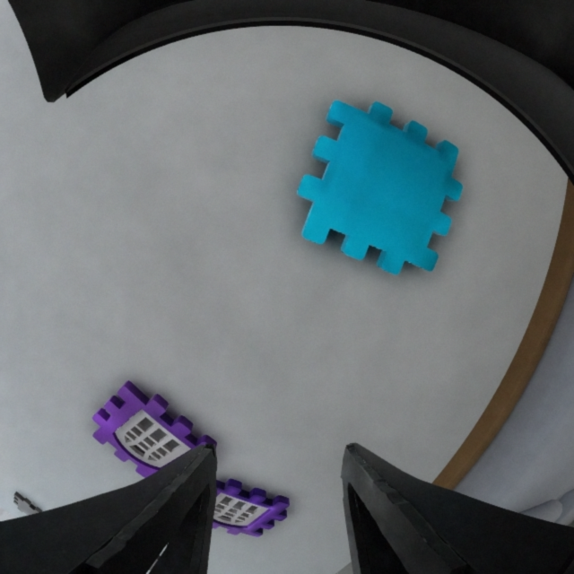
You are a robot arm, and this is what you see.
Of point x=343, y=442 and point x=478, y=199, the camera is farther from point x=343, y=442.
Point x=466, y=430 lies at roughly 12.0 cm from the camera.
In the real scene, point x=497, y=108 and point x=289, y=374 are separated by 14.1 cm, point to point.
The estimated depth of point x=497, y=108 from the camera is 8.1 cm.
The estimated depth of point x=34, y=481 from the camera is 12.7 cm.
The vector from point x=466, y=430 to point x=478, y=199 has a length of 11.7 cm.
In this image, the depth of point x=289, y=374 is roughly 10.5 cm.
From the lens, point x=228, y=517 is about 13.0 cm away.
